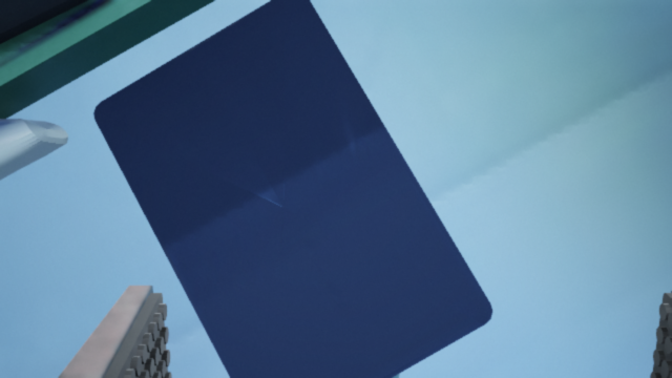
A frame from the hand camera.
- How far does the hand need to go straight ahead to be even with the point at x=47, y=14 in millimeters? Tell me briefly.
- Close to 181 mm.
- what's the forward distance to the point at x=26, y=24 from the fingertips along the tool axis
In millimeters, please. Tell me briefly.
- The point at x=26, y=24: 181 mm.
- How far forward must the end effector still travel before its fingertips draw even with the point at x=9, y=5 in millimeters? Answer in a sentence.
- It's 164 mm.
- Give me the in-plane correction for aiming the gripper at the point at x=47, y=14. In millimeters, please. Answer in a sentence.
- That's 135 mm to the left and 46 mm up.
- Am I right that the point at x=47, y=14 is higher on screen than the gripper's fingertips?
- Yes.
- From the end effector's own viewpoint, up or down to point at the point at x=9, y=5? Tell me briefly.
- Needs to go up.
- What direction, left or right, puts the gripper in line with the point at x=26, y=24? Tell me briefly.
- Left.
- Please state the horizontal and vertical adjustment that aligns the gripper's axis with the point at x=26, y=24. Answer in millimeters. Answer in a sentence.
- To center the point at x=26, y=24 on the tool axis, the gripper moves 144 mm to the left and 42 mm up.
